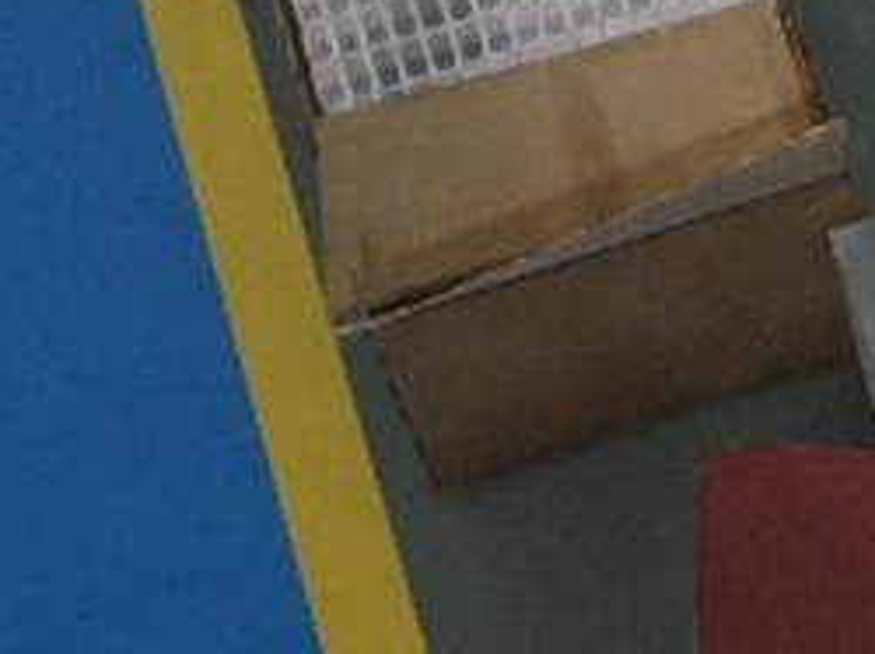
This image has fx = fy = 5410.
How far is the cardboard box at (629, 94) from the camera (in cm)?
511.8
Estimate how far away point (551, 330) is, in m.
5.170
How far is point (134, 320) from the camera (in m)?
5.507
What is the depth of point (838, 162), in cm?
504.6
